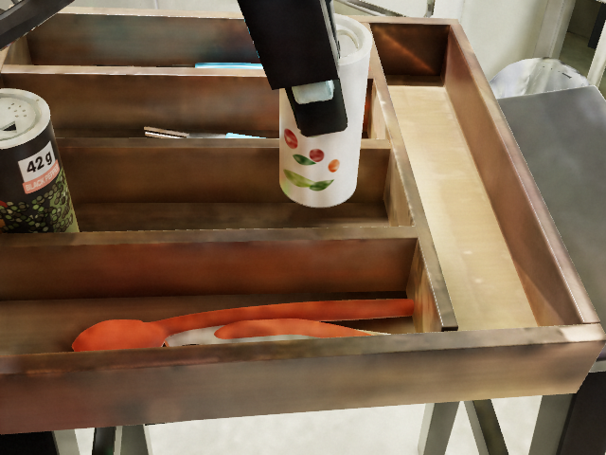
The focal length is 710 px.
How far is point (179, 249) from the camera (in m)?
0.345
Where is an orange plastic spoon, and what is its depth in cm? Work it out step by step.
Position in the image: (105, 333)
Opposite edges: (75, 339), (413, 306)
Size in the image = √((413 − 75)² + (339 − 306)²) = 340 px
Actual size ≈ 16.6 cm
Depth = focal length × actual size ÷ size in the image = 710 × 16.6 ÷ 340 = 34.7 cm
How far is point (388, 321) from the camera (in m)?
0.377
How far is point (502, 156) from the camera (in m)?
0.429
